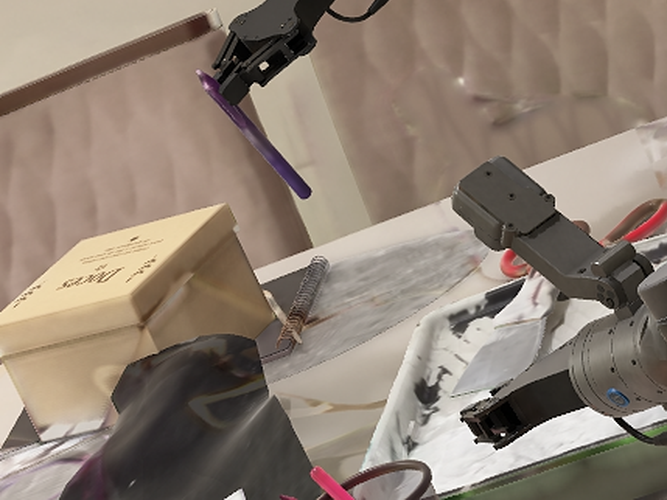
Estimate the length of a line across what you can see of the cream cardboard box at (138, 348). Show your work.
Physical size ≈ 22.5 cm
Edge pixels: (24, 408), (259, 285)
Apparent size = √((259 - 24)² + (408 - 285)²) = 265 px
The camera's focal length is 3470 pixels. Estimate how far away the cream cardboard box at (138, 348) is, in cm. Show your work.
Depth = focal length · physical size / apparent size = 3470 · 22.5 / 265 = 294.6 cm
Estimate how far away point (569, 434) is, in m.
2.380
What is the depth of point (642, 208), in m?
2.851
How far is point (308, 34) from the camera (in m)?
2.621
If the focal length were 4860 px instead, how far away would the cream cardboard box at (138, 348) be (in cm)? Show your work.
Depth = focal length · physical size / apparent size = 4860 · 22.5 / 265 = 412.6 cm
